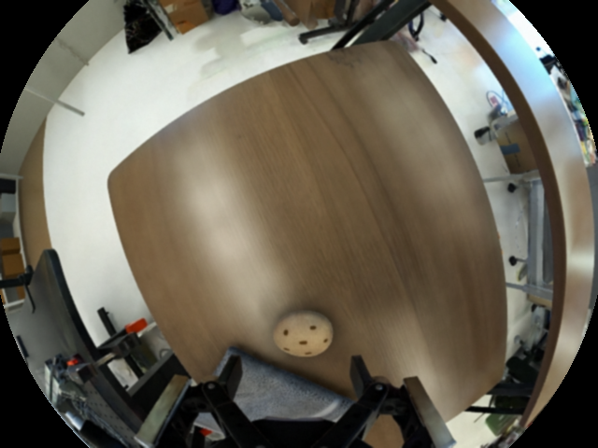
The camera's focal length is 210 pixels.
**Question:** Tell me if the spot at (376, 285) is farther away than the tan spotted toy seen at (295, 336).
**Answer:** Yes

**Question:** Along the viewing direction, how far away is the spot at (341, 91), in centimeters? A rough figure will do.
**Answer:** In camera coordinates, the spot at (341, 91) has a depth of 20 centimeters.

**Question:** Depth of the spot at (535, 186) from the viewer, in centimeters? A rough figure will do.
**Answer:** Along the camera's viewing axis, the spot at (535, 186) is 45 centimeters out.

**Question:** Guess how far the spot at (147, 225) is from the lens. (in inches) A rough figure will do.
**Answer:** The depth of the spot at (147, 225) is 8 inches.

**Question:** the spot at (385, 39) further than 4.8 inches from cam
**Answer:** Yes

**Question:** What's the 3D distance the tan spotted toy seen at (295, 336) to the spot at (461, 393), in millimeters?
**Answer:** The vector from the tan spotted toy seen at (295, 336) to the spot at (461, 393) has a length of 332 millimeters.

